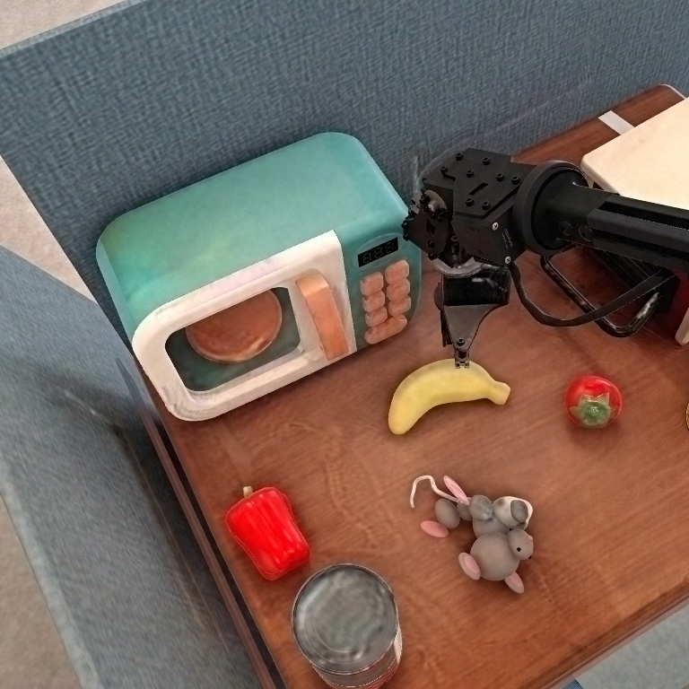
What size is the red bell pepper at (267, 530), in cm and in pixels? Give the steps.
Real size ≈ 6.7 cm
Edges: (243, 488), (290, 569)
Apparent size = √((290 − 243)² + (569 − 488)²) = 94 px
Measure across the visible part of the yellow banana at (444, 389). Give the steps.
Real size ≈ 8.1 cm
Edges: (390, 406), (490, 376)
Apparent size = √((490 − 390)² + (406 − 376)²) = 104 px
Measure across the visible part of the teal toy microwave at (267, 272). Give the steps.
Real size ≈ 17.1 cm
Edges: (224, 171), (310, 373)
Apparent size = √((310 − 224)² + (373 − 171)²) = 220 px
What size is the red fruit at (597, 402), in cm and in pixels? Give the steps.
Real size ≈ 4.0 cm
Edges: (565, 402), (621, 402)
Apparent size = 621 − 565 = 56 px
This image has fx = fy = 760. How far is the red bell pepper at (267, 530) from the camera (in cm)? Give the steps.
Depth = focal length × real size ÷ apparent size = 760 × 6.7 ÷ 94 = 54.2 cm
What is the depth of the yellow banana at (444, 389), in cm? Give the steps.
Depth = focal length × real size ÷ apparent size = 760 × 8.1 ÷ 104 = 59.2 cm
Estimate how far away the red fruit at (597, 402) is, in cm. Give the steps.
Depth = focal length × real size ÷ apparent size = 760 × 4.0 ÷ 56 = 54.3 cm
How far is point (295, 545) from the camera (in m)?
0.520
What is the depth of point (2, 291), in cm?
64.1
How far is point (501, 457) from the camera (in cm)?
57.7
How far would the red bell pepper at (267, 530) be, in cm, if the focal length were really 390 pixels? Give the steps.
Depth = focal length × real size ÷ apparent size = 390 × 6.7 ÷ 94 = 27.8 cm
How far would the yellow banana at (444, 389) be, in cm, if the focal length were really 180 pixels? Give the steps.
Depth = focal length × real size ÷ apparent size = 180 × 8.1 ÷ 104 = 14.0 cm
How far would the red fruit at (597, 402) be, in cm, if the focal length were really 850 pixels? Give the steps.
Depth = focal length × real size ÷ apparent size = 850 × 4.0 ÷ 56 = 60.7 cm
